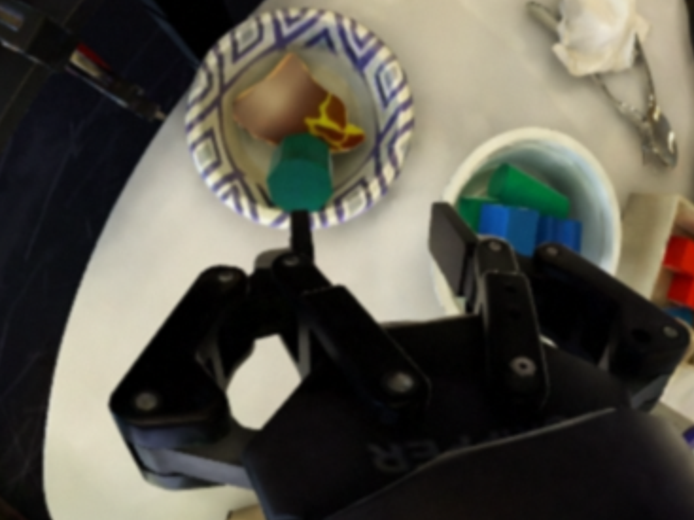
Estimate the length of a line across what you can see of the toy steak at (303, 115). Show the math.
Real size ≈ 5.4 cm
Edge pixels: (273, 145), (328, 92)
Apparent size = sqrt((328 - 273)^2 + (145 - 92)^2) = 76 px
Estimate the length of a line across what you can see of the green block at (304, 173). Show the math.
Real size ≈ 3.8 cm
Edge pixels: (268, 173), (332, 173)
Apparent size = 332 - 268 = 64 px
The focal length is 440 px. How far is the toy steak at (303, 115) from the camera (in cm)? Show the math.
Distance = focal length * real size / apparent size = 440 * 5.4 / 76 = 31.3 cm
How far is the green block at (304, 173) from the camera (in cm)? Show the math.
Distance = focal length * real size / apparent size = 440 * 3.8 / 64 = 26.1 cm
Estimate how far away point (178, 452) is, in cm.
7.4
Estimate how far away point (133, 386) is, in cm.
8.0
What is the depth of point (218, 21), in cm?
54.1
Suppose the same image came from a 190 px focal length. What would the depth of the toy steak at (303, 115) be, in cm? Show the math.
Distance = focal length * real size / apparent size = 190 * 5.4 / 76 = 13.5 cm
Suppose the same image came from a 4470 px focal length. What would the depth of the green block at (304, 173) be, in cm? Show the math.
Distance = focal length * real size / apparent size = 4470 * 3.8 / 64 = 265.4 cm
